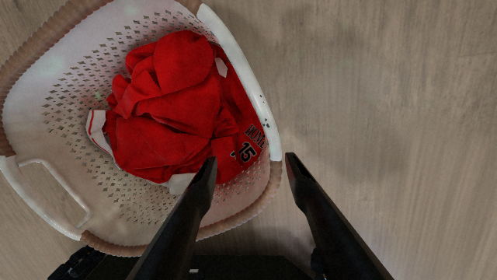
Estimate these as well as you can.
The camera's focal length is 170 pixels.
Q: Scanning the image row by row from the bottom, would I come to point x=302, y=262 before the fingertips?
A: Yes.
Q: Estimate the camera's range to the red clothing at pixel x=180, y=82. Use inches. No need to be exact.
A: 8 inches from the camera.
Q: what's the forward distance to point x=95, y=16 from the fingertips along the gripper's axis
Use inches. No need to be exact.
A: 4 inches along the approach axis.
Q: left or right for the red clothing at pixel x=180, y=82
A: Looks like left.
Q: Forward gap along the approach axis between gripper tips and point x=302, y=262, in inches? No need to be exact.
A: Close to 3 inches.
